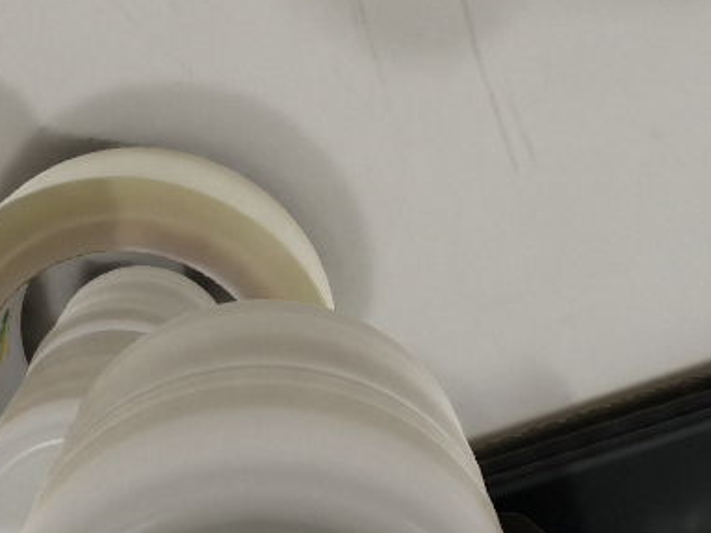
distance from the white cup at (114, 338) to the spot at pixel (225, 532) is roughly 15.0 cm
The z-distance from the camera to the white cup at (114, 338) is 22.5 cm.
In the comparison between the spot at pixel (387, 357) and the spot at pixel (225, 532), the closer to the camera is the spot at pixel (225, 532).
Seen from the camera, the spot at pixel (8, 442) lies at a depth of 18.6 cm.
The segment joining the spot at pixel (387, 357) and the spot at pixel (205, 335) has a length of 2.1 cm.
Of the spot at pixel (188, 504) and the spot at pixel (205, 335), the one farther from the camera is the spot at pixel (205, 335).
